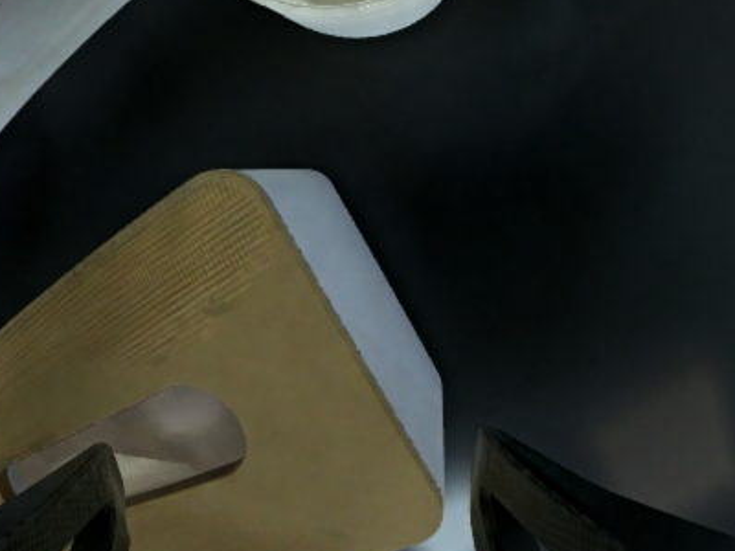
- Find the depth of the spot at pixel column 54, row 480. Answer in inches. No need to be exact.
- 3in
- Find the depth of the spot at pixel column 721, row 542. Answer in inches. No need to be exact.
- 2in
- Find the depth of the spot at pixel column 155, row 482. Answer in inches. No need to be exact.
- 7in
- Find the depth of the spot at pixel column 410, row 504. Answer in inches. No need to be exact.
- 5in
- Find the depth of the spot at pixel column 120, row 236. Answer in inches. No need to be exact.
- 5in
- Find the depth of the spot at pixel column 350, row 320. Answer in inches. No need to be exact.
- 5in
